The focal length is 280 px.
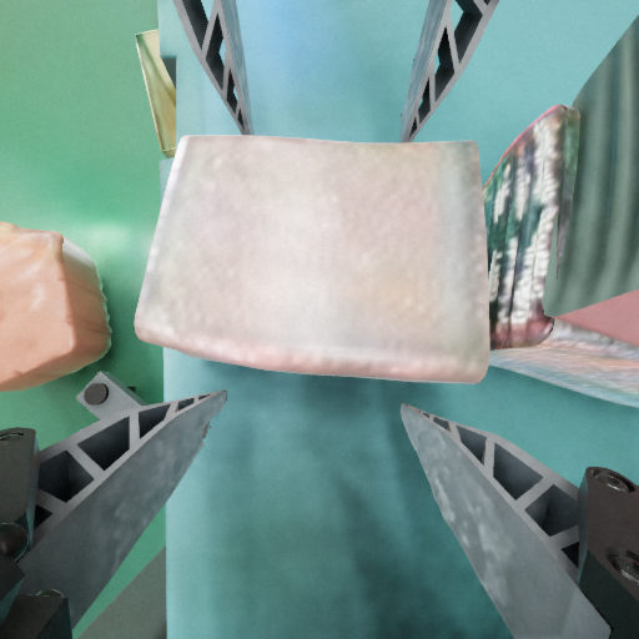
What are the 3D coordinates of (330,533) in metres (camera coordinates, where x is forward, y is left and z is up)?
(0.149, -0.006, -0.115)

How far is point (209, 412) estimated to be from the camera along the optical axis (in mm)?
100

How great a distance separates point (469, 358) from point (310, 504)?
0.12 m

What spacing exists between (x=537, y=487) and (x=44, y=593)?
3.39 inches

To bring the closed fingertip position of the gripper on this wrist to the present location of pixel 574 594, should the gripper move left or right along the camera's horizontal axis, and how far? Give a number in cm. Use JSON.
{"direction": "right", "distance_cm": 4.1}

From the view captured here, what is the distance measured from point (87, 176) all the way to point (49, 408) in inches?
33.20

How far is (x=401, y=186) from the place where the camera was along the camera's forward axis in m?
0.11

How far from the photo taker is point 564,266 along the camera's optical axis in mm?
105

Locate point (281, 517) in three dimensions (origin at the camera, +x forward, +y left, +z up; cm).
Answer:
(15.1, 2.1, -10.7)

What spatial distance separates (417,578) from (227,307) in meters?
0.17

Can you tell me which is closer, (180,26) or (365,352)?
(365,352)

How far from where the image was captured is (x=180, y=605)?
0.14m

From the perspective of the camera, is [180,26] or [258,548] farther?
[180,26]

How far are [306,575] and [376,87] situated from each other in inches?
13.23

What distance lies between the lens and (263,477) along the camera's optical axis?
6.12 inches

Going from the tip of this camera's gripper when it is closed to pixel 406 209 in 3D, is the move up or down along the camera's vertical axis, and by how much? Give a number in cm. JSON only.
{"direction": "up", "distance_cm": 7.8}

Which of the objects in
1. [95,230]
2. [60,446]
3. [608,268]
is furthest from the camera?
[95,230]

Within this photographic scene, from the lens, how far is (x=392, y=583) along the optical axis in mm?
144

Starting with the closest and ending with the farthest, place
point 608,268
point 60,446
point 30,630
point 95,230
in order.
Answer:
point 30,630
point 60,446
point 608,268
point 95,230

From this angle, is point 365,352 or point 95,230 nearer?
point 365,352

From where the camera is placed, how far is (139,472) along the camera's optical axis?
0.212 ft

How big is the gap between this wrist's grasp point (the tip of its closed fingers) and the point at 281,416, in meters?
0.06

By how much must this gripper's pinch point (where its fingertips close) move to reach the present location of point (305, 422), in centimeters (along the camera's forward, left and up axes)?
(4.5, 0.6, -2.6)

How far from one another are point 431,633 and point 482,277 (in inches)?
6.95

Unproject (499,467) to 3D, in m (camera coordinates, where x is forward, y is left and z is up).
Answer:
(0.077, -0.050, -0.041)

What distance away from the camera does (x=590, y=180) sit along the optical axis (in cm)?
10.5

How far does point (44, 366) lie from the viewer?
0.69 meters
